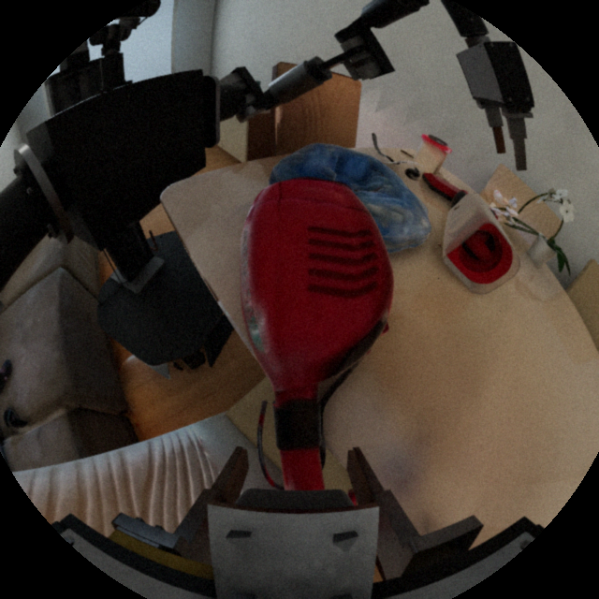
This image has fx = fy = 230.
<question>Is the camera closer to the potted white orchid located at (545, 254) than to the spot at (450, 176)? Return a boolean.</question>
<answer>true</answer>
<question>What's the as-the-crow-flies distance from the spot at (251, 314) to the spot at (341, 396)? (in inches) No need to be exact. Number only.</question>
<answer>5</answer>
<question>Using depth, how far is the potted white orchid located at (545, 254) from the spot at (89, 155)? (in inches) No need to be exact. Number only.</question>
<answer>42</answer>
